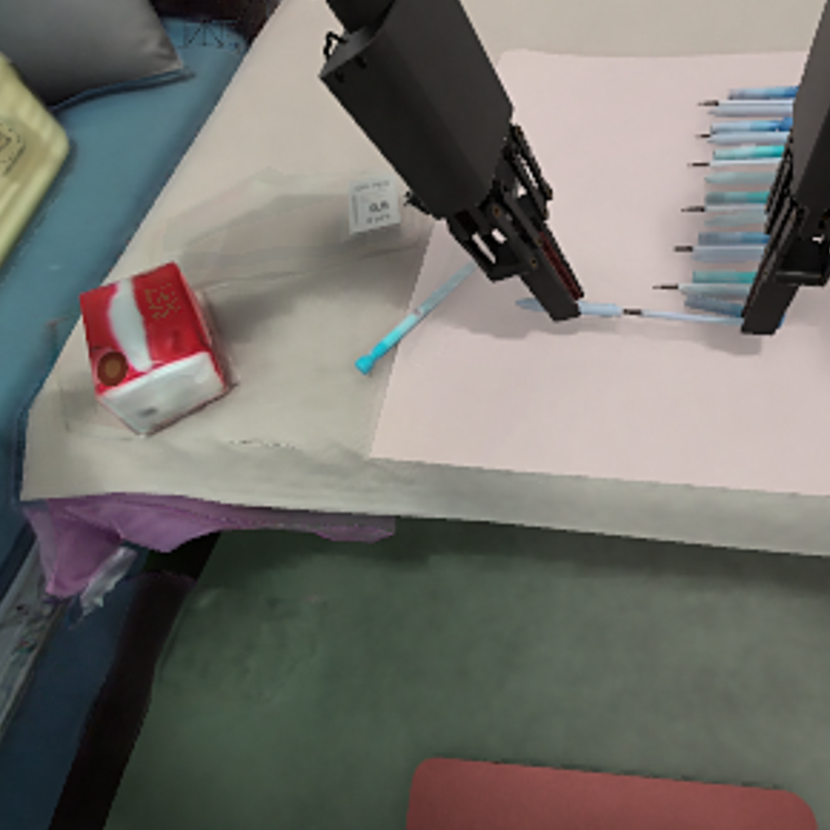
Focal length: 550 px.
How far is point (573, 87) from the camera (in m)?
0.623
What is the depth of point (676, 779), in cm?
66.3
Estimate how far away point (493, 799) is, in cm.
66.8
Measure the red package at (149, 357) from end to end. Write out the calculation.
Physical span ≈ 13.2 cm
Opposite edges: (123, 277), (170, 420)
Span in the image = √((170 - 123)² + (420 - 277)²) = 151 px
